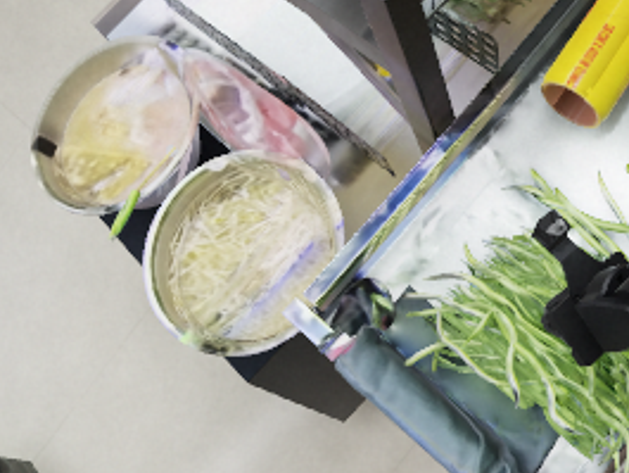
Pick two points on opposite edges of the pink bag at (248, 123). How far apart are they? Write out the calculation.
Physical size ≈ 11.1 cm
Endpoints: (232, 147), (270, 94)
Apparent size = √((270 − 232)² + (147 − 94)²) = 65 px
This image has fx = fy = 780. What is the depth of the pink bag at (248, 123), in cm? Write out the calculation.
Depth = focal length × physical size ÷ apparent size = 780 × 11.1 ÷ 65 = 133.2 cm
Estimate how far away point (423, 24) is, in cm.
76.9
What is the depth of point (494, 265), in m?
0.896
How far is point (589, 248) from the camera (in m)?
0.886
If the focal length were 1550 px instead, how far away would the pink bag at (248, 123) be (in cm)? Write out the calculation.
Depth = focal length × physical size ÷ apparent size = 1550 × 11.1 ÷ 65 = 264.7 cm
